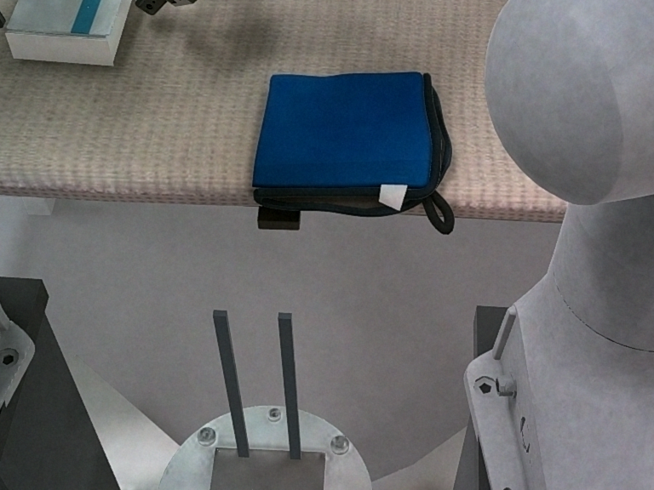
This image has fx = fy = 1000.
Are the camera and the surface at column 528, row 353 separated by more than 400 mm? yes
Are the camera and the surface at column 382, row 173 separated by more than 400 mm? yes
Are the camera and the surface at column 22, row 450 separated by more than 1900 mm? no
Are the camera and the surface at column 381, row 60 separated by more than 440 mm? yes
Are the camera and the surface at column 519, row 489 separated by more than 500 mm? yes
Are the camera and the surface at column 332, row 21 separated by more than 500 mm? yes
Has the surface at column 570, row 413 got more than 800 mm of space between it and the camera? no
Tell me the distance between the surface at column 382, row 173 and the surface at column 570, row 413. 300 mm
